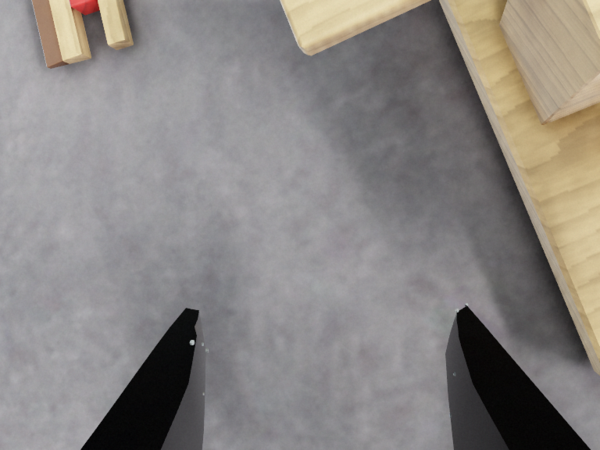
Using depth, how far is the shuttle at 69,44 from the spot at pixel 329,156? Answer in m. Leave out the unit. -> 0.068
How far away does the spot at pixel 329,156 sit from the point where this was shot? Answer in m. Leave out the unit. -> 0.158
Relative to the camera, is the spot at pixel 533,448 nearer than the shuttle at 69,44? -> Yes
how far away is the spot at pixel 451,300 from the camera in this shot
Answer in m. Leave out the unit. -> 0.152
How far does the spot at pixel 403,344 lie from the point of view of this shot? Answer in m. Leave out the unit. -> 0.154
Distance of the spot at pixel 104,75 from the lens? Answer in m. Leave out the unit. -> 0.168
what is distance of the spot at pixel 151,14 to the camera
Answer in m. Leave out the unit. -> 0.166
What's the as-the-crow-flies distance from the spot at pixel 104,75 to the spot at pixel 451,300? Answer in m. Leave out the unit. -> 0.100
